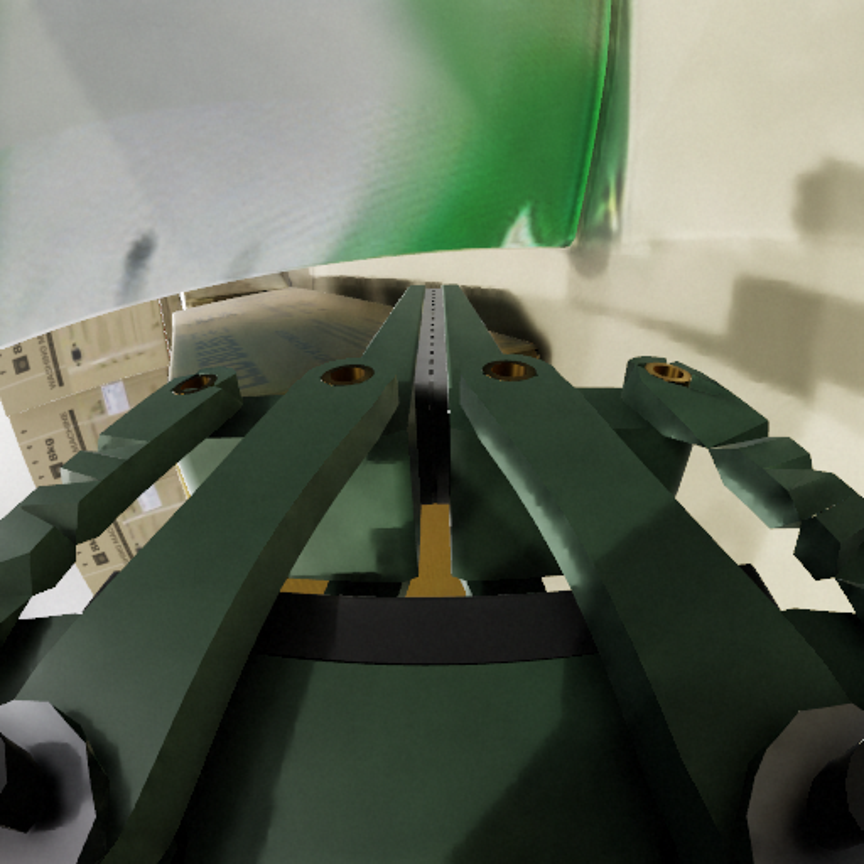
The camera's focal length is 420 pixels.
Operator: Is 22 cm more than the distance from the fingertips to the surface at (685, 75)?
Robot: yes
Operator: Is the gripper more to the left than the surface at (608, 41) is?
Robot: yes
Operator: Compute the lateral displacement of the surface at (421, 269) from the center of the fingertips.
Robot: 0.9 cm left
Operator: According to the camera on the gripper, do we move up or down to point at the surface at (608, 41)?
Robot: up
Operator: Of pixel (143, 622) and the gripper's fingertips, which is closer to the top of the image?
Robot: the gripper's fingertips
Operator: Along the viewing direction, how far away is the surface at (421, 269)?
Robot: approximately 25.6 cm
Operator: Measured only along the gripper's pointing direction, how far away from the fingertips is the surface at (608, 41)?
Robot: approximately 4.3 cm
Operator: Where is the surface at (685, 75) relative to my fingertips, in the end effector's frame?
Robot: 8.4 cm right / 9.3 cm up / 2.0 cm forward
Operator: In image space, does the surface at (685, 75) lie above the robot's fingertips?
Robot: yes
